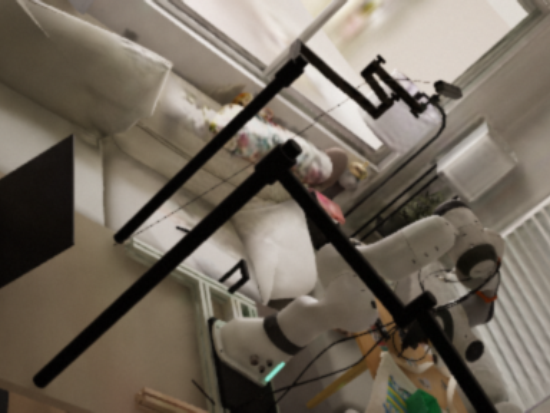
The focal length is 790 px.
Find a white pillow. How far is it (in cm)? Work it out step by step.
Pixel: (277, 247)
Endpoints: (265, 207), (287, 298)
Span in pixels = √((287 - 265)² + (298 - 207)²) = 94 px
True span ≈ 44.3 cm
Distance from the camera = focal length × true span / span in pixels = 790 × 44.3 / 94 = 372.3 cm
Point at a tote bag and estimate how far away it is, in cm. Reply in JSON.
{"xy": [393, 400], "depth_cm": 218.7}
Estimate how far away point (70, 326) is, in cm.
175.5
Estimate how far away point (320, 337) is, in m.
3.442
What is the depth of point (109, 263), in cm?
201.7
